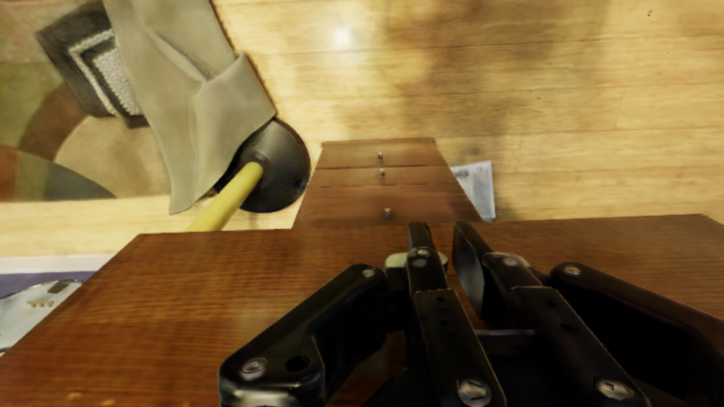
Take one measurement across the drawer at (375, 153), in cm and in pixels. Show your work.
Actual size ≈ 35.1 cm
Endpoints: (319, 155), (440, 151)
Size in the image = √((440 - 319)² + (155 - 151)²) = 121 px
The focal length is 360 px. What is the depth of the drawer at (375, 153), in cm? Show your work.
Depth = focal length · actual size / size in the image = 360 · 35.1 / 121 = 104.4 cm
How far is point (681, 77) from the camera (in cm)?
110.3
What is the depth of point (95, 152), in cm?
120.5
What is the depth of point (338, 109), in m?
1.150
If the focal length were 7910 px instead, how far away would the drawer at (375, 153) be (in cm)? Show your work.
Depth = focal length · actual size / size in the image = 7910 · 35.1 / 121 = 2294.6 cm
